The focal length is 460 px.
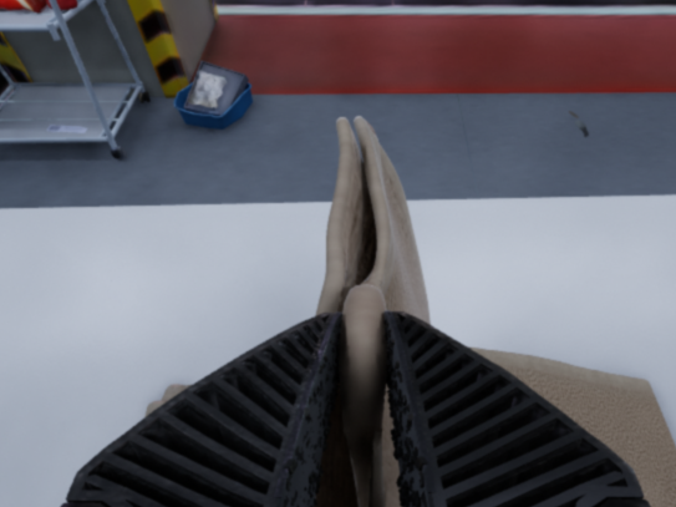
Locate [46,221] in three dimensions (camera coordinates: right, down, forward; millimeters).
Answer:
(-305, -34, 519)

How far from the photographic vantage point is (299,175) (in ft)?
5.74

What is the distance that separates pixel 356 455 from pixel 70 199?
190.2 cm

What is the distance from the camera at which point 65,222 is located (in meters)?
0.52

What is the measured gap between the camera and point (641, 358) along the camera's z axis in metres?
0.37

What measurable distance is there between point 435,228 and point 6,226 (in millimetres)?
449

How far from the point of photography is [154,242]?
491 mm

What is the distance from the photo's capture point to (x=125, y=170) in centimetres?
182.2

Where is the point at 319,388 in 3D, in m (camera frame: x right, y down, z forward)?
(-0.003, 0.023, 0.080)

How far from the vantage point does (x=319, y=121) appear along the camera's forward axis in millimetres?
1964

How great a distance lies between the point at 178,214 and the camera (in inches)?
20.23

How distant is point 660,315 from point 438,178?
1.34 meters

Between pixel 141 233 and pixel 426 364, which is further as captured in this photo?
pixel 141 233

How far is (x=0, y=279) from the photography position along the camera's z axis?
472mm

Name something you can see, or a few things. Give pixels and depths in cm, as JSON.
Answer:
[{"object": "blue bin", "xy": [218, 123], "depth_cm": 192.6}, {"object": "rack", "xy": [96, 102], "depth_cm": 171.0}]

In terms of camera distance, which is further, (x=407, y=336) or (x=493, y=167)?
(x=493, y=167)

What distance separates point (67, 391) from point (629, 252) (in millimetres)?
527

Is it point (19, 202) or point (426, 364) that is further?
point (19, 202)
